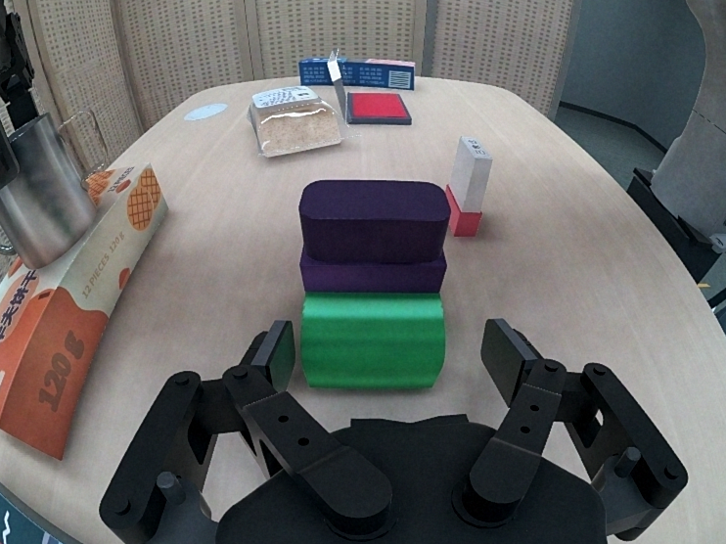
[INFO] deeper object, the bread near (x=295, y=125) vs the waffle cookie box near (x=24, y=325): The bread
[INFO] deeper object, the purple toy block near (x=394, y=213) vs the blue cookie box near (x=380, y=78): The blue cookie box
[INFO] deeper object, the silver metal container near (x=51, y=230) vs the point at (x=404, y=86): The point at (x=404, y=86)
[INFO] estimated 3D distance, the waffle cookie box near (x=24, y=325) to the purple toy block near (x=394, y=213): 20.4 centimetres
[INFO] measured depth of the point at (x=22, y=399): 8.5 centimetres
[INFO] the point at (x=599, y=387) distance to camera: 7.7 centimetres
